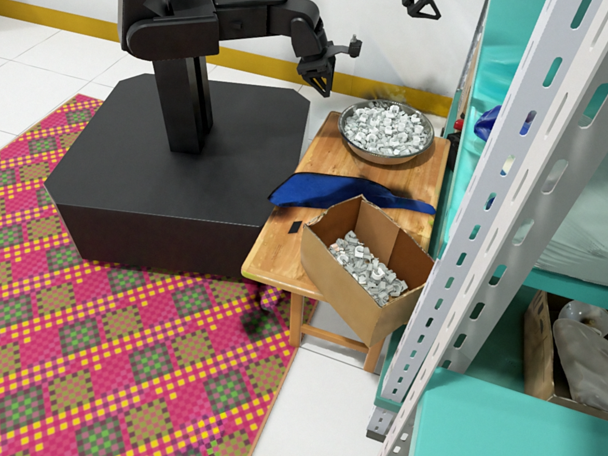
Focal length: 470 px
Query: How far off is the spot at pixel (196, 140) from whoever took this picture?
Result: 48.0 inches
Query: What's the z-distance of the spot at pixel (359, 424) from the camera?
Result: 41.3 inches
Query: What is the distance between the camera and the bowl @ (365, 155)?
Result: 45.1 inches
Query: Check: the spot at pixel (220, 128) nearer than 100 inches to camera? (yes/no)
Result: yes
Query: Depth estimate for the blue cloth @ (322, 188), please.
Result: 43.0 inches
Query: What's farther from the viewpoint: the spot at pixel (290, 370) or the spot at pixel (476, 398)?
Result: the spot at pixel (290, 370)
Query: Not the pixel distance, the real one: how far is the spot at pixel (109, 166) from the bowl @ (365, 155)?
Result: 25.7 inches
